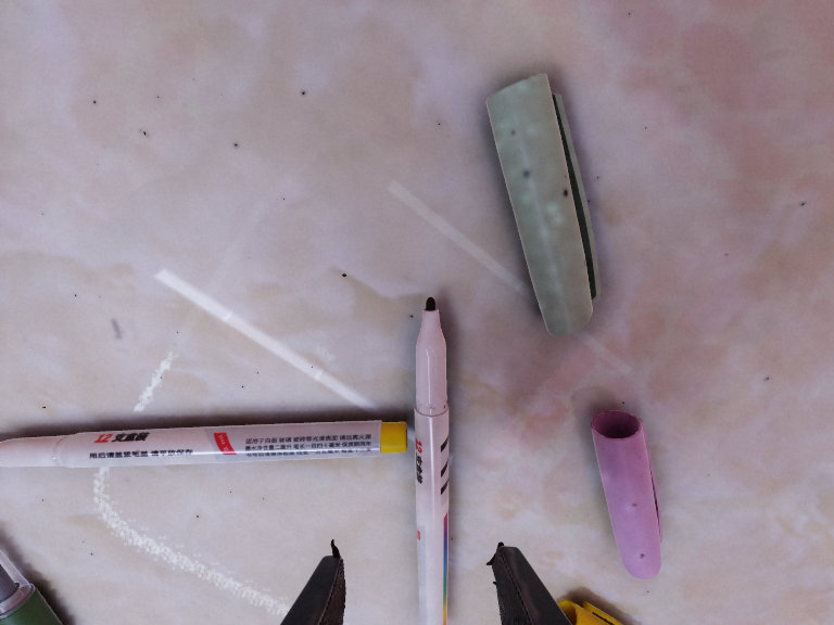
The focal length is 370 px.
Input: how far left-right is the white pen at pixel (432, 357) relative to the hand
Output: 3 mm to the right
Input: Is the light green pen cap at pixel (569, 254) within a radius of 34 mm around the gripper fingertips? (yes/no)
Output: No
Input: does the gripper need to shift right to line up with point (462, 144)
(yes/no)
Output: Yes
Input: Is the pink pen cap at pixel (643, 560) inside 100 mm of the manipulator's finger tips? (yes/no)
Output: Yes
Input: which way in the cam pic up or down so the jaws face the white pen at pixel (432, 357)
Output: Up
Input: With respect to the TCP, which is closer, point (798, 155) or point (311, 359)?
Output: Point (311, 359)
Input: How far is it, along the gripper's heading, from the fingertips to the white pen at pixel (432, 357)?
Output: Around 23 mm
